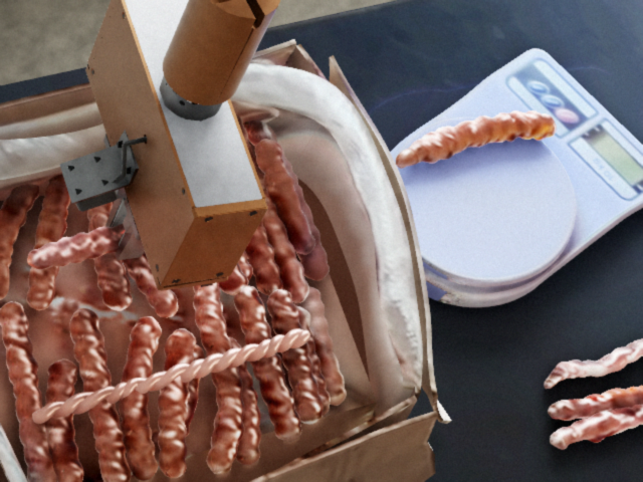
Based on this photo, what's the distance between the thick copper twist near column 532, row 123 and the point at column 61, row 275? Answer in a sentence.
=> The thick copper twist near column 532, row 123 and the point at column 61, row 275 sit about 0.37 metres from each other.
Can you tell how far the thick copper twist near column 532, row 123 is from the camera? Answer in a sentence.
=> Along the camera's viewing axis, the thick copper twist near column 532, row 123 is 1.43 metres out.
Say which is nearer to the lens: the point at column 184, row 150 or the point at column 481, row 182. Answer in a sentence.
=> Looking at the point at column 184, row 150 and the point at column 481, row 182, the camera sits closer to the point at column 184, row 150.
